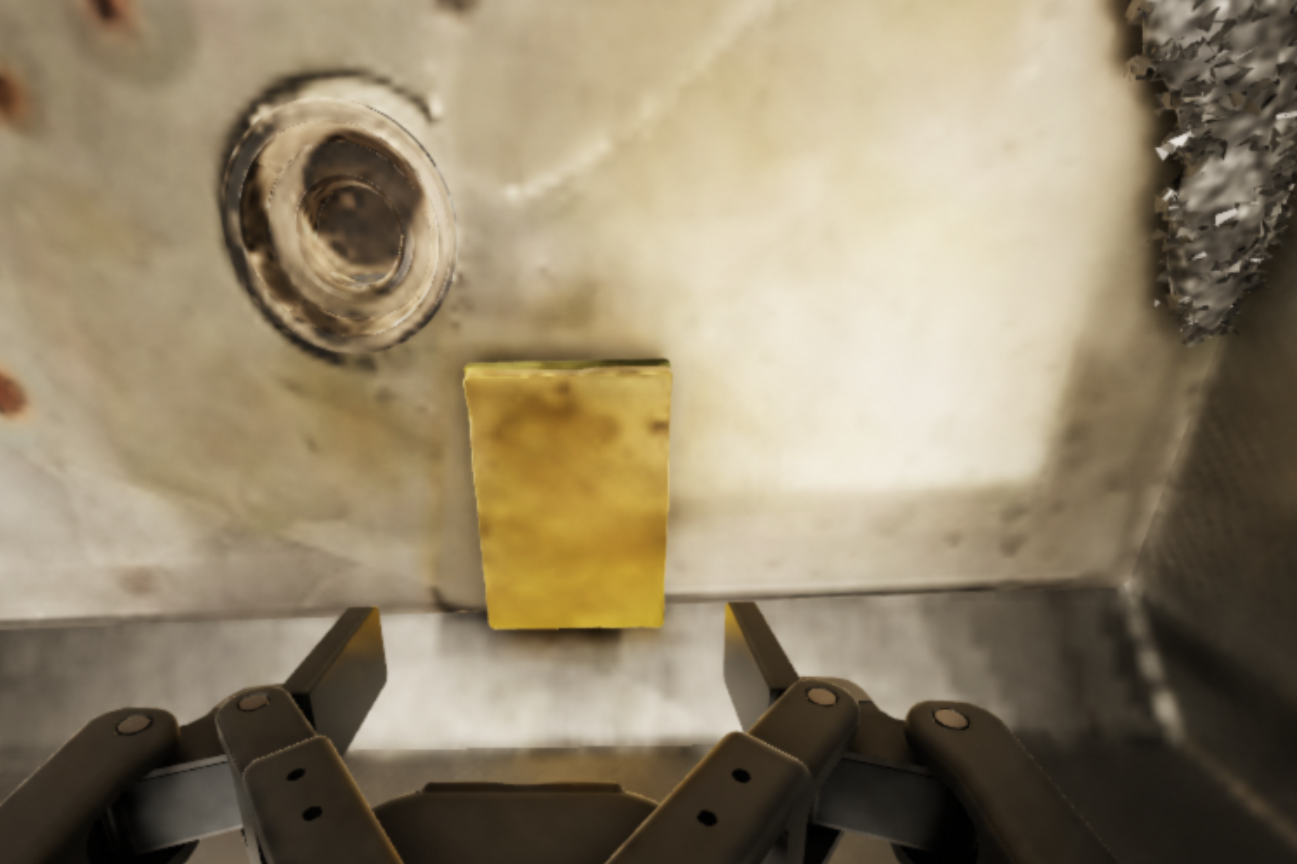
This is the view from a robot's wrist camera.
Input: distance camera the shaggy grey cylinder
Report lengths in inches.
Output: 6.4 inches
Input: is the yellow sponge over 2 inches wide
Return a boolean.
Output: true
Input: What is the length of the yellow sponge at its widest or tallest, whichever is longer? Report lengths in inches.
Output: 4.1 inches
